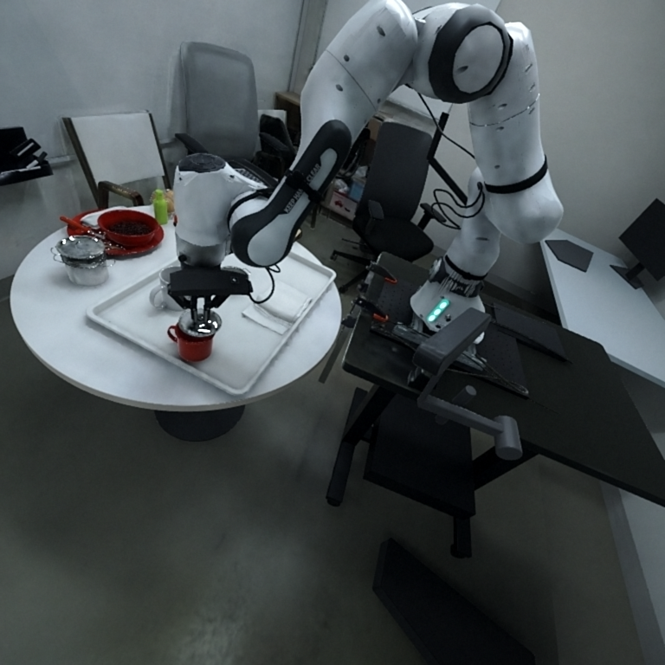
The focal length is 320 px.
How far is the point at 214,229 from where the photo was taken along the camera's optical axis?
1.827 ft

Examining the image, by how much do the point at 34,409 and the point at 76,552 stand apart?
0.599 metres

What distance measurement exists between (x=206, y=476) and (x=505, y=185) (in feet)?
4.561

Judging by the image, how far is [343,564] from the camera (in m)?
1.231

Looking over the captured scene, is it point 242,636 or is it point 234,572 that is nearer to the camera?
point 242,636

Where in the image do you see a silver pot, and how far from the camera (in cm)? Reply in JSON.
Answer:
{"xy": [98, 276], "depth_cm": 85.4}

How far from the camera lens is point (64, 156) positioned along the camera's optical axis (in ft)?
4.907

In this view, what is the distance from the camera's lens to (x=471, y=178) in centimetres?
75.0

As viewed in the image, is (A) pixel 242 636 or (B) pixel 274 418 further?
(B) pixel 274 418

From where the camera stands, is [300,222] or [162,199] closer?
[300,222]

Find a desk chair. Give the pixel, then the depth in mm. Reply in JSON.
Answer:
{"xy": [386, 181], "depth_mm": 2228}

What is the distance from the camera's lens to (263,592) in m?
1.106

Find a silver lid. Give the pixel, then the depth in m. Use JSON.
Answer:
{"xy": [215, 319], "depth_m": 0.759}

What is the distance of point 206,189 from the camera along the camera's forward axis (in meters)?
0.502

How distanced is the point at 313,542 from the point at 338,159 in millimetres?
1331

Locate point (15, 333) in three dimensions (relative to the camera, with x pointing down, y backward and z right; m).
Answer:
(0.006, -1.472, -1.460)

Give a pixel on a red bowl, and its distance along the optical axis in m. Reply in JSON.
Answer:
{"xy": [125, 216], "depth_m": 1.041}

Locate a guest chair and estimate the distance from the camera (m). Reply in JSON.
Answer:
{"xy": [130, 159], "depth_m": 1.701}

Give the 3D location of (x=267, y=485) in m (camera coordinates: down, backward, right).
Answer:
(0.643, -1.347, -0.271)

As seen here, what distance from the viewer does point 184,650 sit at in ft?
3.154

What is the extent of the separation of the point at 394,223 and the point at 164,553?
230.1 cm

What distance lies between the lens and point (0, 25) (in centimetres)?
112.5
